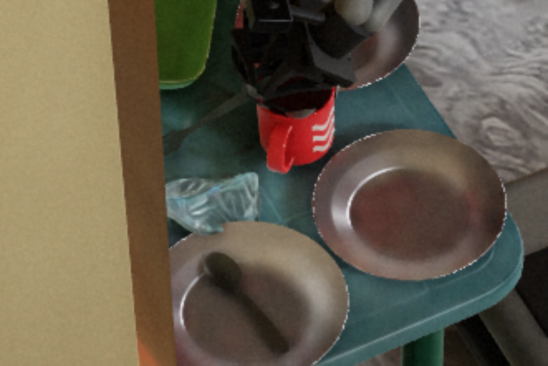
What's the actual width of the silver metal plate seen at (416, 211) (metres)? 0.21
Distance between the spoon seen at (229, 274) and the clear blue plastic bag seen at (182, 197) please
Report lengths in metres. 0.10
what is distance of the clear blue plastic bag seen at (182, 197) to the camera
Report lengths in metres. 3.38
